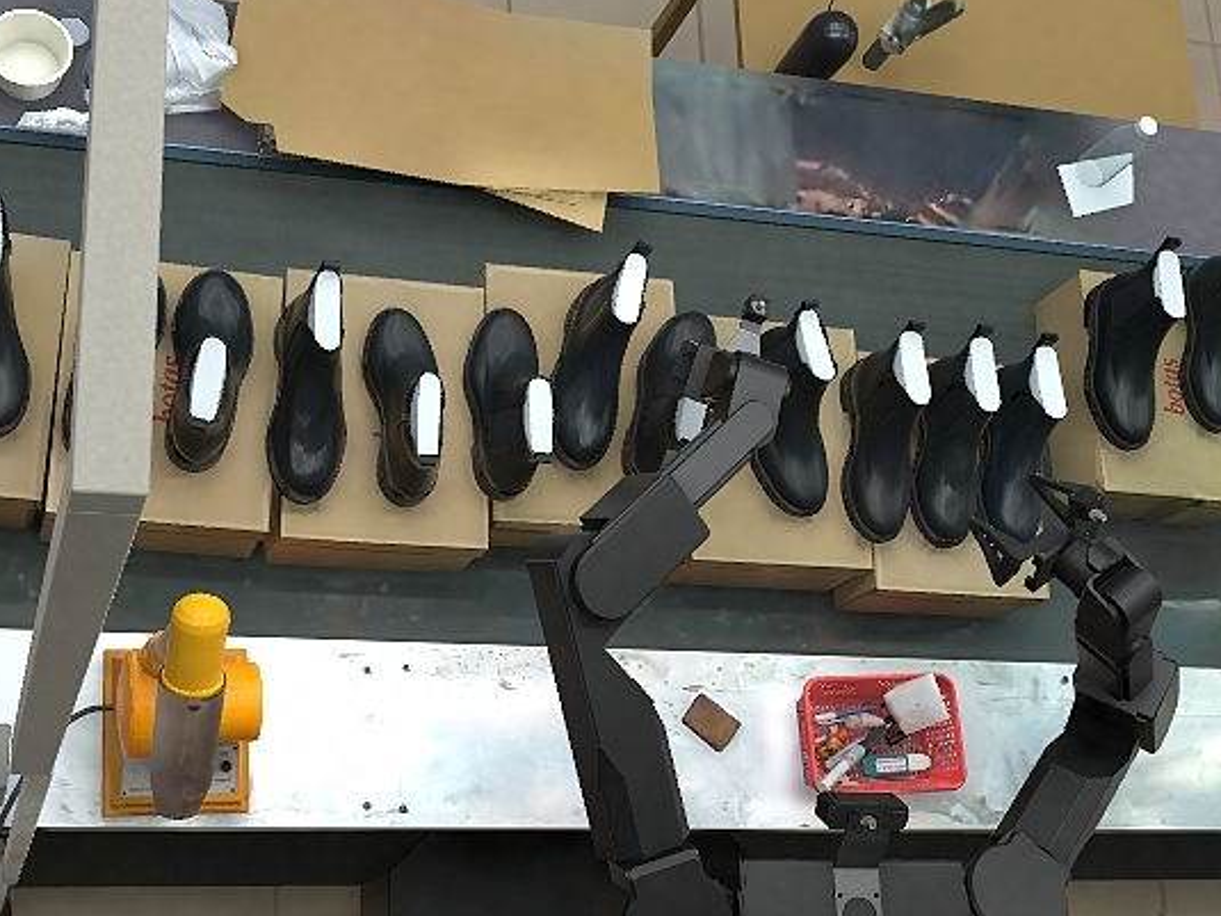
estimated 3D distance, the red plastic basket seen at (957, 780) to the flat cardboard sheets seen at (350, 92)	1.20 metres.
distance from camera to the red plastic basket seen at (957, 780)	2.43 metres.
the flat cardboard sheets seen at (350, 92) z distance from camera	2.47 metres.
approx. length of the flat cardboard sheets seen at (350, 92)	0.59 metres.
